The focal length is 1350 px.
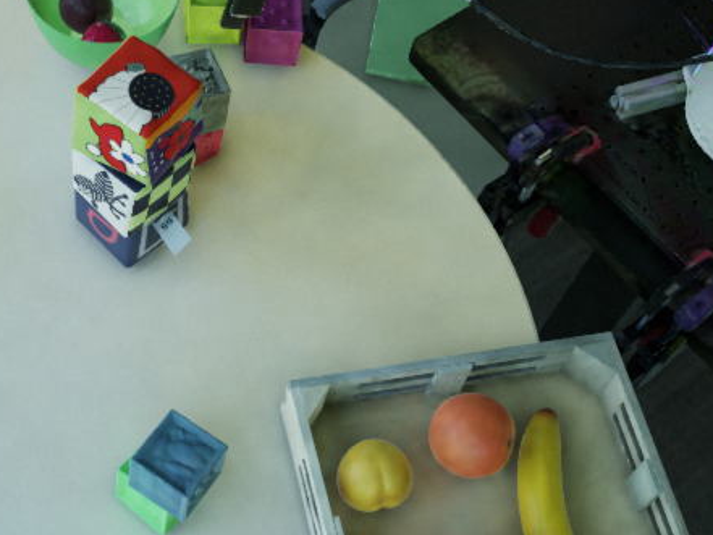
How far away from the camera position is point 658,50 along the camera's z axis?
1.51m

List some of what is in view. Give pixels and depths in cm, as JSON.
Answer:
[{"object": "multicolored toy cube", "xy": [109, 125], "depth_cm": 104.1}, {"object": "orange fruit", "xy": [464, 438], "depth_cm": 112.9}, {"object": "blue block", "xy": [180, 456], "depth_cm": 103.6}, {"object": "yellow banana", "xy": [550, 513], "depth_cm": 113.3}]

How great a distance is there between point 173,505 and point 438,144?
1.21 meters

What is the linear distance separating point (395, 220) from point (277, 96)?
182 millimetres

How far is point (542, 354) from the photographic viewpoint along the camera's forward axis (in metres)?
1.21

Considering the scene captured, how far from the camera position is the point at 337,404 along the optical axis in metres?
1.19

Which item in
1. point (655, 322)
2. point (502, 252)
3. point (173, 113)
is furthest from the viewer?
point (655, 322)

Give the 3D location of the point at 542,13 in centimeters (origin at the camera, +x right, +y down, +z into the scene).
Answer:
(20.8, -28.4, 152.7)

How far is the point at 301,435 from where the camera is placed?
3.680 feet

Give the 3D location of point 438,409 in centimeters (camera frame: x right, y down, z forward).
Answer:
(7.0, 12.1, 115.7)

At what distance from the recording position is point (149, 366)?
1.19m

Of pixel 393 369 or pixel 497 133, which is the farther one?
pixel 497 133

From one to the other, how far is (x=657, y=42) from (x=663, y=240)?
10.22 inches

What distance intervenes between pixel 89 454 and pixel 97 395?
0.06 metres

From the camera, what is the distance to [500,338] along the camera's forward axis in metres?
1.27

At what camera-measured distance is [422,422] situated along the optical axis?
1202 millimetres

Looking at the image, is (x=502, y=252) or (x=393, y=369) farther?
(x=502, y=252)

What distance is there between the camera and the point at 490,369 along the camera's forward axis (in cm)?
121.0
